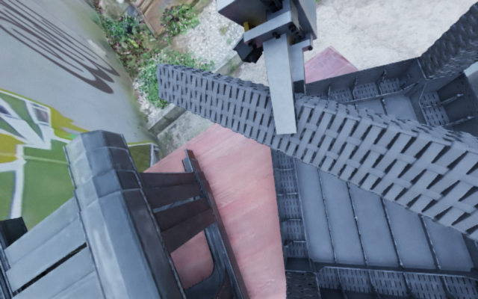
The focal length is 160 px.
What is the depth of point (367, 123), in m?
0.122
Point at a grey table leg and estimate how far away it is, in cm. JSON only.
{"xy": [455, 51], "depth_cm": 30.9}
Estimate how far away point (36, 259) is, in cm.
27.6
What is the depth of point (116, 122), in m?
1.274
